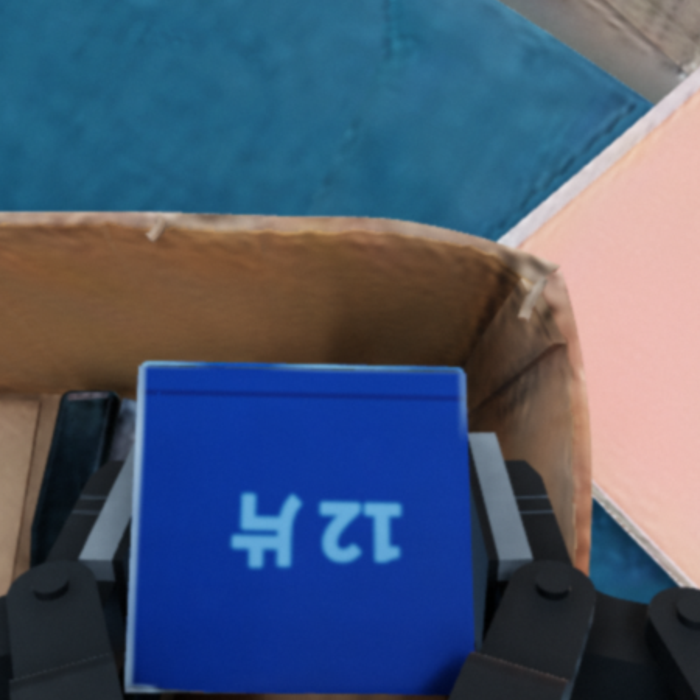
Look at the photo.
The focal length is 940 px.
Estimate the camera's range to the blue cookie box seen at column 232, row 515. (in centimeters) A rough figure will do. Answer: 12 centimetres
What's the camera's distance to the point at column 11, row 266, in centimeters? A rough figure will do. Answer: 23 centimetres
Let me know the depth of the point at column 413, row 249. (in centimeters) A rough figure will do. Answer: 21 centimetres
